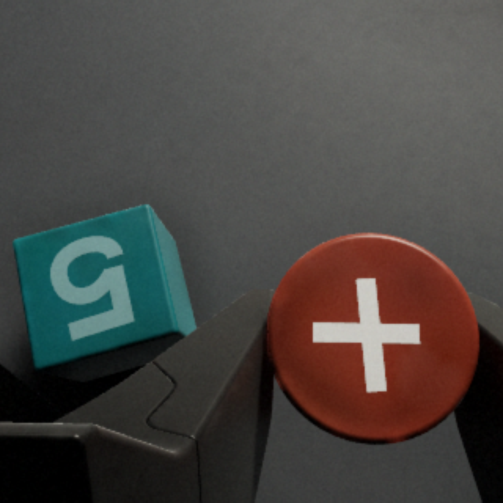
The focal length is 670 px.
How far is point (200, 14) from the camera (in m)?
0.188
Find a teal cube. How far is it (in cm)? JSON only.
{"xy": [69, 280], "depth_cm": 13.8}
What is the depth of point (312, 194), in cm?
17.4
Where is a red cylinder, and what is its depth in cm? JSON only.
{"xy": [382, 379], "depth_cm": 8.8}
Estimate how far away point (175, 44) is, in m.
0.185
